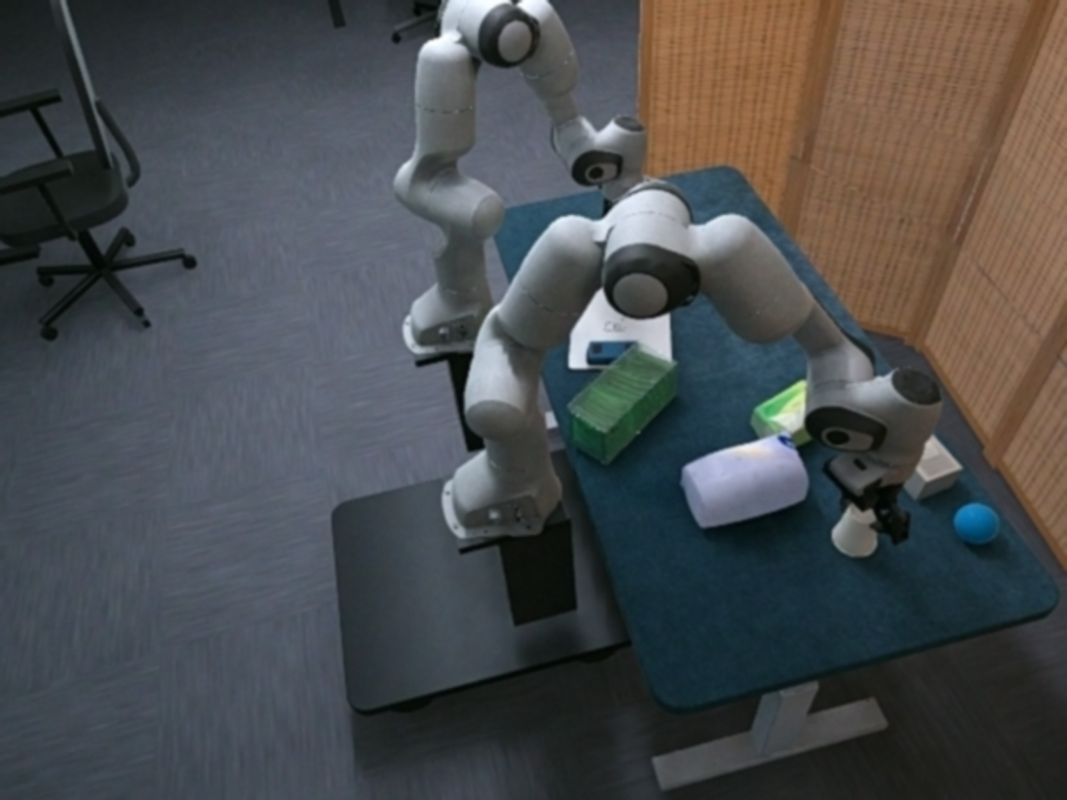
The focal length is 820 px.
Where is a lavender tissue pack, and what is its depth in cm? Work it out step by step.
Location: (772, 470)
Opposite edges: (686, 499), (803, 463)
Size in pixels = sqrt((803 - 686)^2 + (499 - 463)^2) = 122 px
True size: about 21.1 cm
Distance = focal length * true size / size in pixels = 820 * 21.1 / 122 = 141.8 cm
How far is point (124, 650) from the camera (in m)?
2.23
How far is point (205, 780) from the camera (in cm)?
197.6
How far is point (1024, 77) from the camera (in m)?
2.04
